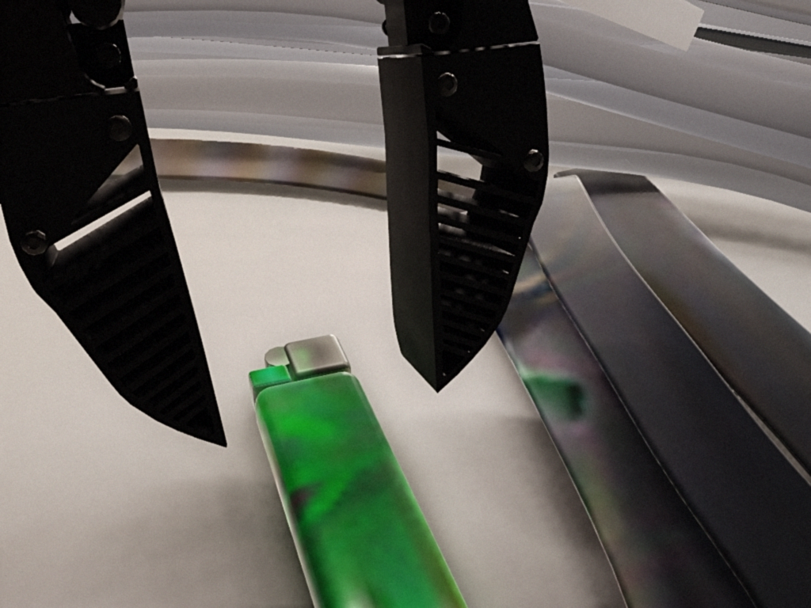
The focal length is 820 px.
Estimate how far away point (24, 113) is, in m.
0.120
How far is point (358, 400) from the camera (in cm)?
16.8
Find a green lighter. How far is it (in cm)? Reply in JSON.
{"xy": [320, 484], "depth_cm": 15.0}
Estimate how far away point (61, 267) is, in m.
0.134
